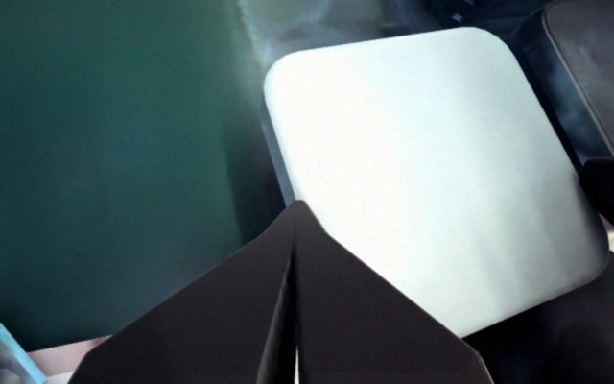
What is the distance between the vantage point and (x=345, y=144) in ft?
0.377

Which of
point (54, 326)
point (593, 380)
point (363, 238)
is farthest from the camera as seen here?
point (593, 380)

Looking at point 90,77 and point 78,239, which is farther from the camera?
point 90,77

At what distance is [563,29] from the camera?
0.541 feet

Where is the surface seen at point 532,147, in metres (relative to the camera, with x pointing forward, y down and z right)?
(0.129, -0.018, 0.091)

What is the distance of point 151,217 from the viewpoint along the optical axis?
148mm

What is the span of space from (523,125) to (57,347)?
0.673ft

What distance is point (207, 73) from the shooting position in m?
0.174

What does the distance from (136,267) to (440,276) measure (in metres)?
0.125

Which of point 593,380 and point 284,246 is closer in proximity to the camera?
point 284,246

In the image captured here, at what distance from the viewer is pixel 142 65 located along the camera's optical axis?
16.7 centimetres

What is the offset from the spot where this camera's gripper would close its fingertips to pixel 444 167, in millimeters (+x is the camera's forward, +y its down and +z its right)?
(12, -17, 54)

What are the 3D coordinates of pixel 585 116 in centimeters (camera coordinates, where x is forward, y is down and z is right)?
(15.5, -3.7, 13.6)

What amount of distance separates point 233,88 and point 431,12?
0.152m

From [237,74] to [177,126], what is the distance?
0.147ft

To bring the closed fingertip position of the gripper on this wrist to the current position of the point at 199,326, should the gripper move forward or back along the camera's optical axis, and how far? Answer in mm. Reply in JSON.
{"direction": "back", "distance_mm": 70}

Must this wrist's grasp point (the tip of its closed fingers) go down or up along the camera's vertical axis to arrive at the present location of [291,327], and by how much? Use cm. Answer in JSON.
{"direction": "down", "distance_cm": 2.7}

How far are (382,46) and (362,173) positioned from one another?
0.187 feet

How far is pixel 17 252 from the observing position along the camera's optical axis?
0.438 ft

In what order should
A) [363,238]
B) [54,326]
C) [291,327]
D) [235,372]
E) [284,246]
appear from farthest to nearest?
[54,326] → [363,238] → [291,327] → [284,246] → [235,372]

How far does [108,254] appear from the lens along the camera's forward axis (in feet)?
0.460

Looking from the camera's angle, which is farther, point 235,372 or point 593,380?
point 593,380

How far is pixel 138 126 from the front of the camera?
15.8cm

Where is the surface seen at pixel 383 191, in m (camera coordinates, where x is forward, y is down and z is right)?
(0.112, 0.000, 0.027)

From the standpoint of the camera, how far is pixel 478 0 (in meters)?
0.197

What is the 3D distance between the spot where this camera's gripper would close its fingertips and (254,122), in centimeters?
8.3
